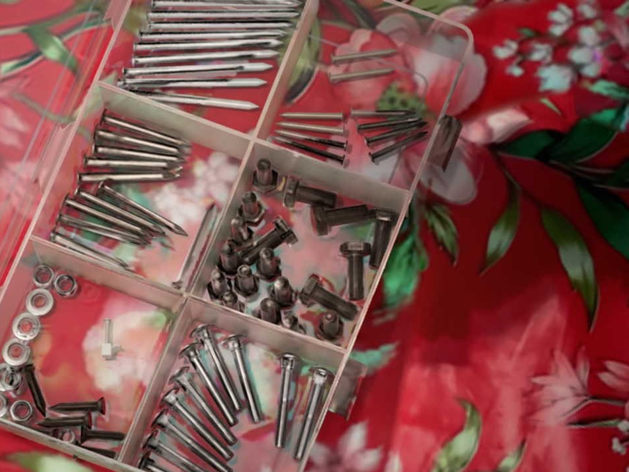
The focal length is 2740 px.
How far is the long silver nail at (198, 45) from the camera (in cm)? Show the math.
Physical size ≈ 6.5 cm
Edges: (133, 46), (278, 45)
Size in the image = √((278 − 133)² + (46 − 45)²) = 145 px
Depth = focal length × physical size / size in the image = 2740 × 6.5 / 145 = 122.8 cm
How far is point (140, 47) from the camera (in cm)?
122.7
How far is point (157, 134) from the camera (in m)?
1.214
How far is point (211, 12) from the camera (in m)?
1.230
